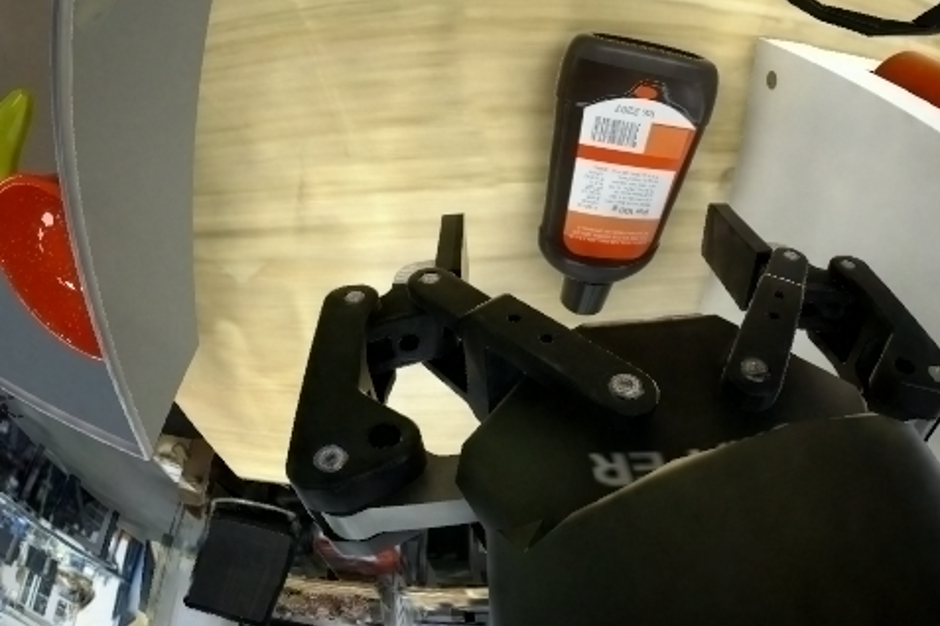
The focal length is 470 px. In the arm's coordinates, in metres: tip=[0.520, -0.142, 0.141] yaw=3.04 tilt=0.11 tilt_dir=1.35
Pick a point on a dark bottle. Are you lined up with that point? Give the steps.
Dark bottle: pixel (627, 193)
Going straight down, the gripper lands at: (561, 150)
Gap right in the picture ≈ 0.033 m
Gap up in the picture ≈ -0.022 m
Picture right, in the arm's axes = (cos(yaw), sin(yaw)) = (cos(3.04), sin(3.04)) = (-0.995, 0.101)
Picture up, in the arm's axes = (-sin(yaw), cos(yaw)) = (-0.101, -0.995)
Move = gap right × picture right + gap up × picture up = 0.033 × (-0.995, 0.101) + (-0.022) × (-0.101, -0.995) = (-0.031, 0.025) m
New position = tip + move = (0.520, -0.142) + (-0.031, 0.025) = (0.489, -0.117) m
Length of the move = √((-0.031)² + 0.025²) = 0.040 m
Lined up (within 0.02 m)? 0.040 ≥ 0.02, so no
